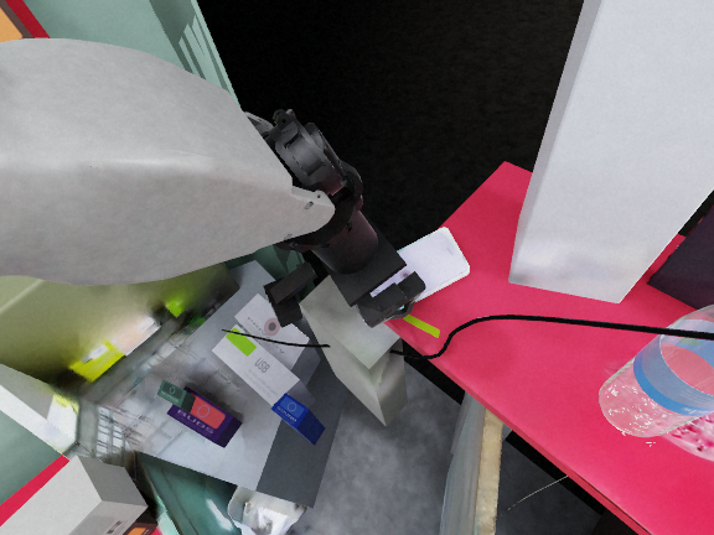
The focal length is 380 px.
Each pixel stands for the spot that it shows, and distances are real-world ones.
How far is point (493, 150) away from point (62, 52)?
roughly 227 centimetres
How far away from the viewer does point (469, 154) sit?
roughly 218 centimetres
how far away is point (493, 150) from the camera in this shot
roughly 217 centimetres
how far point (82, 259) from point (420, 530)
roughly 138 centimetres
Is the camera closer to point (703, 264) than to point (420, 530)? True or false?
true
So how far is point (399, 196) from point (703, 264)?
roughly 174 centimetres
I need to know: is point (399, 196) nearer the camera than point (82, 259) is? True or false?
false
